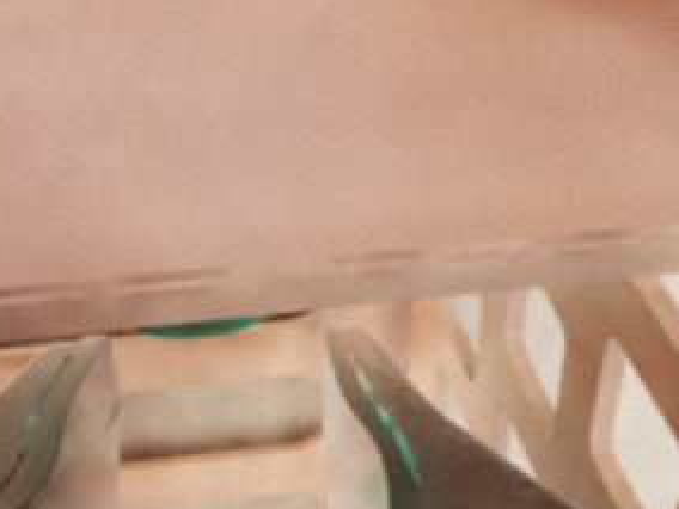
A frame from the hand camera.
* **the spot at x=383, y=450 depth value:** 10.4 cm
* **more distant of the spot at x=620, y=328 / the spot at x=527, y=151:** the spot at x=620, y=328
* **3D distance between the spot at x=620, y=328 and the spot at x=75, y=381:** 5.7 cm
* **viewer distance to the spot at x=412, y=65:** 6.7 cm
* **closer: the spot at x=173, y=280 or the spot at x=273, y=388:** the spot at x=173, y=280
